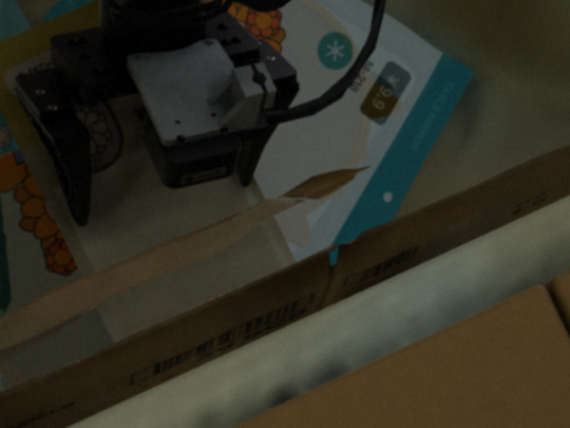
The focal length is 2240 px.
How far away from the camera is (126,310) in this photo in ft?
4.175

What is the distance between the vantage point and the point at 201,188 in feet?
4.238

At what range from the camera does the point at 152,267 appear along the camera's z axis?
1011 mm

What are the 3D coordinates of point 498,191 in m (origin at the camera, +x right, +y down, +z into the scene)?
(0.106, -0.011, 1.113)

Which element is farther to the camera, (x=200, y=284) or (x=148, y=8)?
(x=200, y=284)

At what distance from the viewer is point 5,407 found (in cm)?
106.1

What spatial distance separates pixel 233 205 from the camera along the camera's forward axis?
1293mm

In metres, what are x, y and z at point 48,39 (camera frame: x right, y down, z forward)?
(-0.136, -0.100, 1.289)

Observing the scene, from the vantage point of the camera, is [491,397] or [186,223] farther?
[186,223]

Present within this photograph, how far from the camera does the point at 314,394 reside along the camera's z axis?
2.482ft

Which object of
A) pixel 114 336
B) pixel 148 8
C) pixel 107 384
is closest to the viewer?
pixel 107 384

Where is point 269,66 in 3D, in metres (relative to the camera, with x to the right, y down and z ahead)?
(-0.009, -0.082, 1.247)

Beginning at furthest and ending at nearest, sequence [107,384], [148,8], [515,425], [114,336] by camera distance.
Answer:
[114,336] → [148,8] → [107,384] → [515,425]

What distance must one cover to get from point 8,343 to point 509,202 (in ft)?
0.931

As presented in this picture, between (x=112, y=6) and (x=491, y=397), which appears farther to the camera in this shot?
(x=112, y=6)

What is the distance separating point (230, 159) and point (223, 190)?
0.421 feet

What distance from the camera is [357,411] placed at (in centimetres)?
75.7

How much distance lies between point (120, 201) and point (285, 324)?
166 millimetres

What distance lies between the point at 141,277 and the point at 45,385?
0.090 m

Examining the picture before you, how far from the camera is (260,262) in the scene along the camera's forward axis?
1292 mm

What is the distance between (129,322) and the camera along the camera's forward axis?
4.172 ft

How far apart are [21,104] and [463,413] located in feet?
1.788

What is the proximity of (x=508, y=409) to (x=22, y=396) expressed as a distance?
0.358 meters
